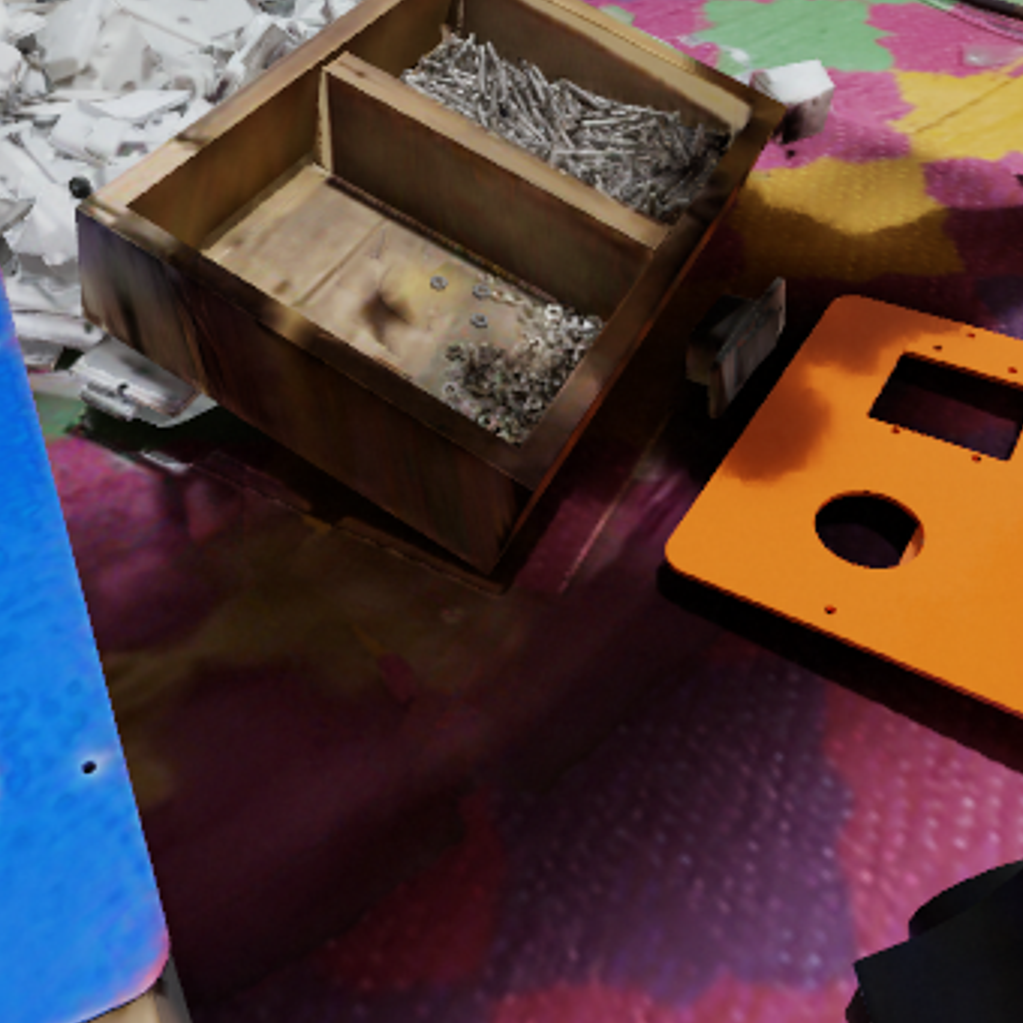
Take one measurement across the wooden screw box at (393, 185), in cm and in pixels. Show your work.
Actual size ≈ 15.3 cm
Edge pixels: (238, 87), (640, 342)
Size in the image = √((640 - 238)² + (342 - 87)²) = 476 px
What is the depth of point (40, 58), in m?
0.459
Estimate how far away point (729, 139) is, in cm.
41.1
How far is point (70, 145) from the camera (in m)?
0.401
